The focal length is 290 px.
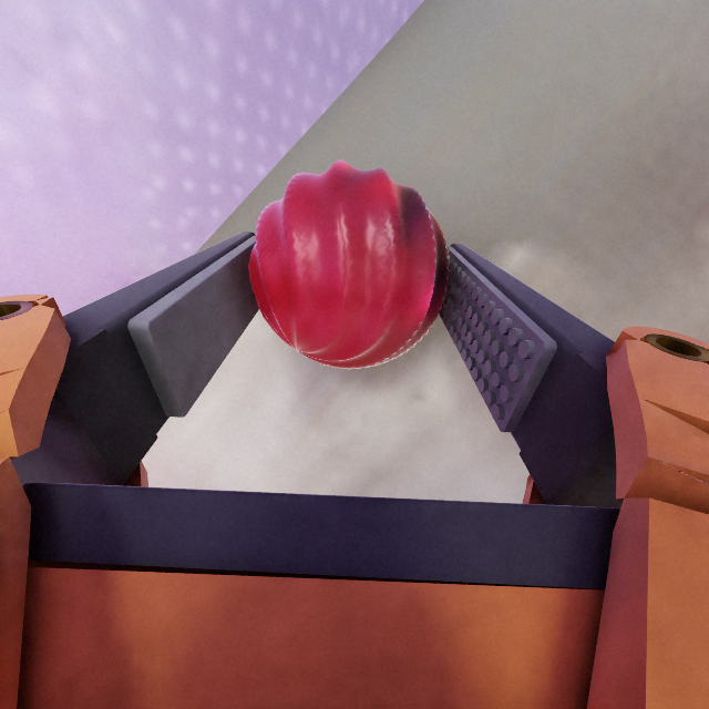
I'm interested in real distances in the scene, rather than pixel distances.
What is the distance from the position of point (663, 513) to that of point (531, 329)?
0.117 feet

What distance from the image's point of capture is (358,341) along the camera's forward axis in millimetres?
74

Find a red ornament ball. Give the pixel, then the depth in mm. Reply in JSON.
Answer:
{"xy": [337, 250], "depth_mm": 63}

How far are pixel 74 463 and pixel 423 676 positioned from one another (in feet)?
0.158

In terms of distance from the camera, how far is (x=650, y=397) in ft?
0.084

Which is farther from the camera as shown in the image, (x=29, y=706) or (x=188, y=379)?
(x=188, y=379)

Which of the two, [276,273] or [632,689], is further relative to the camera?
[276,273]

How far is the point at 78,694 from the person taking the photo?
1.3 centimetres

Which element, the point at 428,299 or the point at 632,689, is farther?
the point at 428,299

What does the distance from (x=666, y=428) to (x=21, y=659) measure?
42 millimetres

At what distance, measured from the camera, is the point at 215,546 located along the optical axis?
0.73 inches

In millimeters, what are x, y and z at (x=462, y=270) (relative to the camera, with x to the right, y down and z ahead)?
(30, -23, 79)

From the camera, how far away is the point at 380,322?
70 millimetres

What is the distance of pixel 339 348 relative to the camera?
77mm

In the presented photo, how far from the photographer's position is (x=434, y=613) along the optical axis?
16 millimetres

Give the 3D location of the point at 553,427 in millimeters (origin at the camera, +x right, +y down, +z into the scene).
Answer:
(30, 11, 44)

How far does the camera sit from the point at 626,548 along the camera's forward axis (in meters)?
0.017
